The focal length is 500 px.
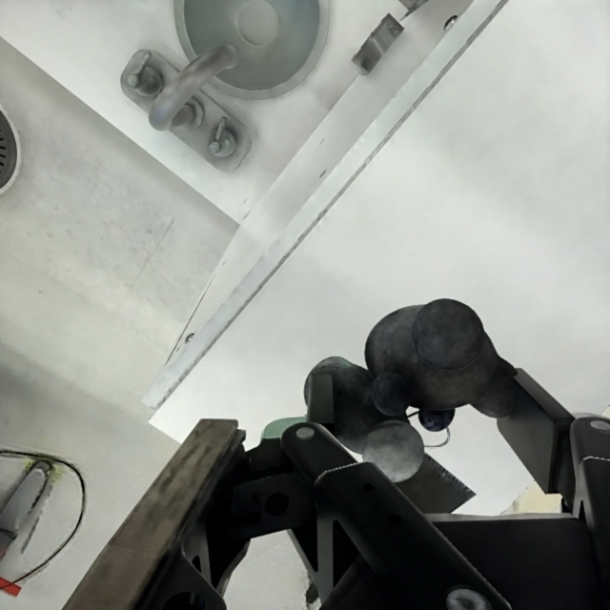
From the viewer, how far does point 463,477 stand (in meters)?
0.298

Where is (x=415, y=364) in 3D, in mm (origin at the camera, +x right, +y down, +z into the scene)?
(32, 17, 145)

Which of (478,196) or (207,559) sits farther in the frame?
(478,196)

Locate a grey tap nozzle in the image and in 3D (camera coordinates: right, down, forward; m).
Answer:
(187, 85), at (-0.097, -0.181, 0.413)

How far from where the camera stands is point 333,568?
9.7 centimetres

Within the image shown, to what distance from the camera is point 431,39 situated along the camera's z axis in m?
0.230

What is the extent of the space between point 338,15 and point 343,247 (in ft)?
1.330

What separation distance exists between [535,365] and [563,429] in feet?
0.493

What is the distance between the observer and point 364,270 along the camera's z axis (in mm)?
247

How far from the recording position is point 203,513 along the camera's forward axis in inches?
3.75

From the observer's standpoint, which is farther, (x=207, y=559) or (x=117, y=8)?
(x=117, y=8)

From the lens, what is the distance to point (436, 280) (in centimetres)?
24.8

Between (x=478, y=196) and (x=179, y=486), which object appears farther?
(x=478, y=196)

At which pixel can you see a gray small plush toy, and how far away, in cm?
[429,359], 13.3 cm

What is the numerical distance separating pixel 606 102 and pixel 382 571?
0.722ft

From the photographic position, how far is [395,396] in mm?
131

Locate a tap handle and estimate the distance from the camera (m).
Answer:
[145,77], 0.518 m

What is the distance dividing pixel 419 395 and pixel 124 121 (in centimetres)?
55.3

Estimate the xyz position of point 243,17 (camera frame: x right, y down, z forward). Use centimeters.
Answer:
(-7.2, -33.8, 59.0)

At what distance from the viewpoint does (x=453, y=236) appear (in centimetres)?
23.9
